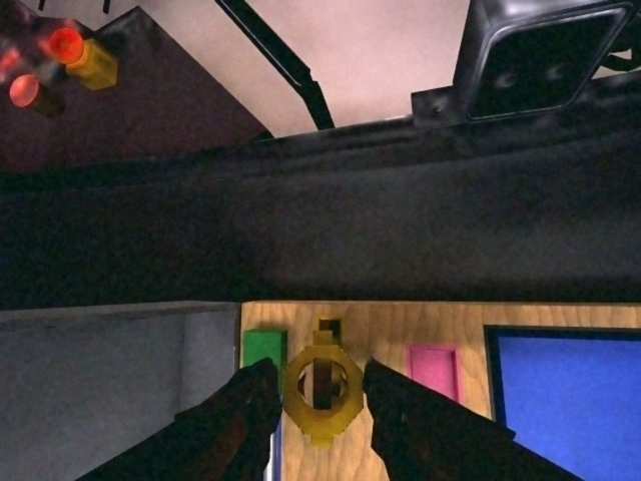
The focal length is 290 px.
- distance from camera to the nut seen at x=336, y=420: 3.5 in.
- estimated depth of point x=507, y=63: 4.4 in.
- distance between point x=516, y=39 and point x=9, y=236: 13.2 in.
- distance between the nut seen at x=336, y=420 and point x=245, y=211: 4.7 in.
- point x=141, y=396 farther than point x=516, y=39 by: 1.3 in.
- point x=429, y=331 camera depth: 4.6 in.
